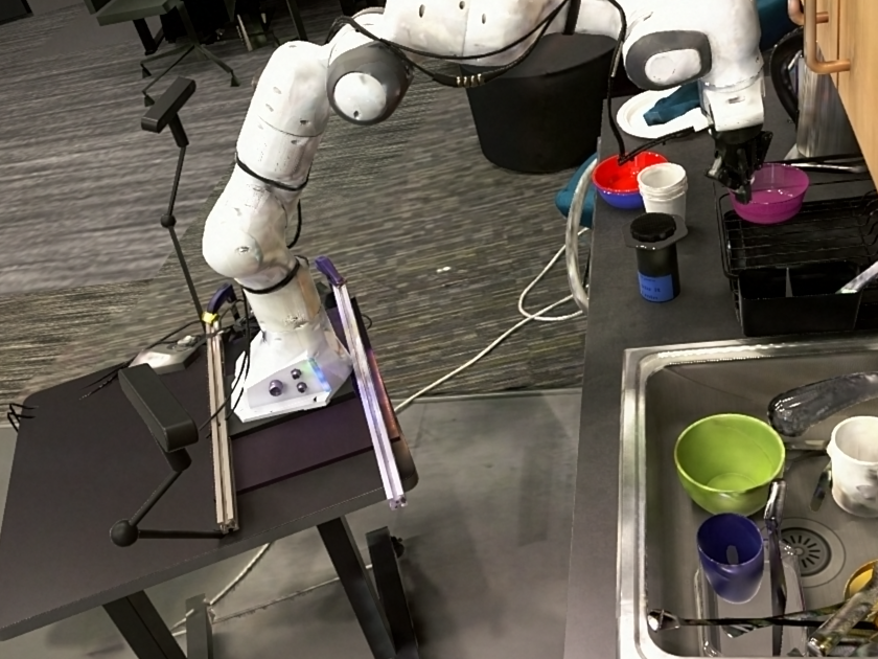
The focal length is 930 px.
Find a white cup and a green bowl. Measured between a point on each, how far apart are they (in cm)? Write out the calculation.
White cup: pixel (877, 477), depth ≈ 119.0 cm
Green bowl: pixel (722, 478), depth ≈ 134.1 cm
Offset across the image ≈ 15.6 cm
Depth offset = 134.1 − 119.0 = 15.1 cm
Total distance = √(offset across the image² + depth offset²) = √(15.6² + 15.1²) = 21.7 cm
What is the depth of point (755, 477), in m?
1.322
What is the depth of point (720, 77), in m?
1.234
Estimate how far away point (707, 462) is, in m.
1.344
